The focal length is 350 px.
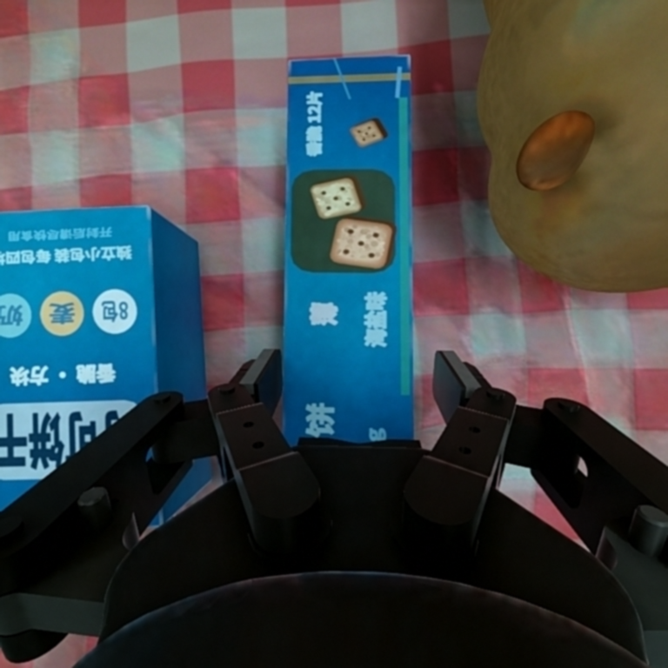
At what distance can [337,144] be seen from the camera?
0.145 metres

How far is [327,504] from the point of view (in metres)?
0.068

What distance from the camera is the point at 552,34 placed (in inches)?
4.13

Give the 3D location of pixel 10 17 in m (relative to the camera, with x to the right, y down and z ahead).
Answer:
(-0.192, -0.188, 0.208)

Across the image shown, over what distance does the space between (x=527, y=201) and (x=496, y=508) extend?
106mm

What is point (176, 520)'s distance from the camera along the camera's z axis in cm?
6.5

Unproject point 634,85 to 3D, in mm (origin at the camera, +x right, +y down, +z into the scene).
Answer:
(80, -66, 94)

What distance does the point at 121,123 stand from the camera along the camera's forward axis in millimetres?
201

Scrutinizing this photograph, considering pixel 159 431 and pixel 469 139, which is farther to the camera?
pixel 469 139

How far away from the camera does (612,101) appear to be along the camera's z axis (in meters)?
0.097

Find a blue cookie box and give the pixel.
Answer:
(370, 183)

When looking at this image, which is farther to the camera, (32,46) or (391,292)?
(32,46)

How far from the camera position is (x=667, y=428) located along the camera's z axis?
0.179 meters

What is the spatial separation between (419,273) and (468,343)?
4.5cm

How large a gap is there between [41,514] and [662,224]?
17.0cm

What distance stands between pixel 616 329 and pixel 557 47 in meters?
0.139

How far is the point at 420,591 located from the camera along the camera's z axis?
0.027 metres

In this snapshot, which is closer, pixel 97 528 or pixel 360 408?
pixel 97 528
